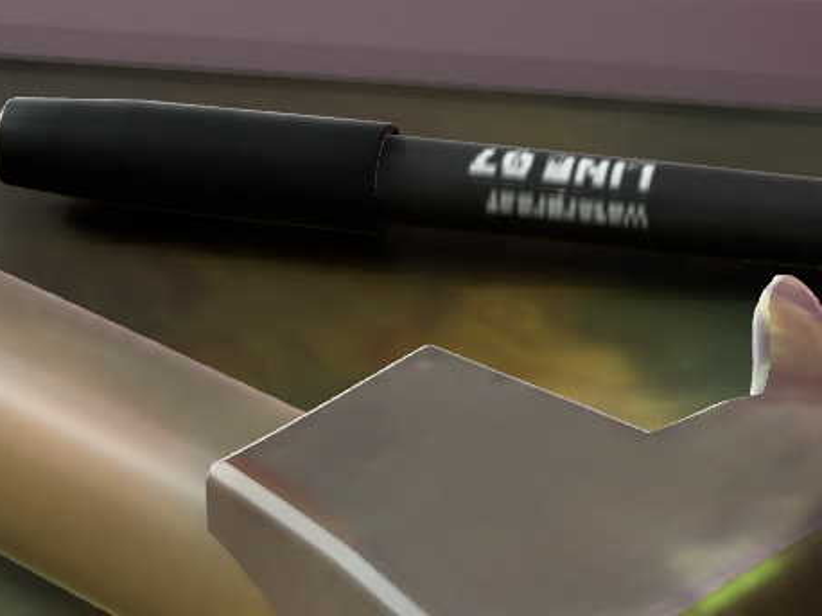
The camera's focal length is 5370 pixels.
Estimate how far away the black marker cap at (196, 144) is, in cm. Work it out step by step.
True size: about 1.3 cm
Edges: (189, 213), (200, 106)
Size in pixels = sqrt((200 - 189)^2 + (213 - 106)^2) = 108 px
Distance from the camera = focal length * true size / size in pixels = 5370 * 1.3 / 108 = 64.6 cm
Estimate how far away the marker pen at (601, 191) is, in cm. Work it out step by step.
True size: about 1.0 cm
Edges: (596, 245), (605, 156)
Size in pixels = sqrt((605 - 596)^2 + (245 - 156)^2) = 89 px
Distance from the camera = focal length * true size / size in pixels = 5370 * 1.0 / 89 = 60.3 cm
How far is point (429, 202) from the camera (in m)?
0.620
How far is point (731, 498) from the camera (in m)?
0.495
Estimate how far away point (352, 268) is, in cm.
62.2
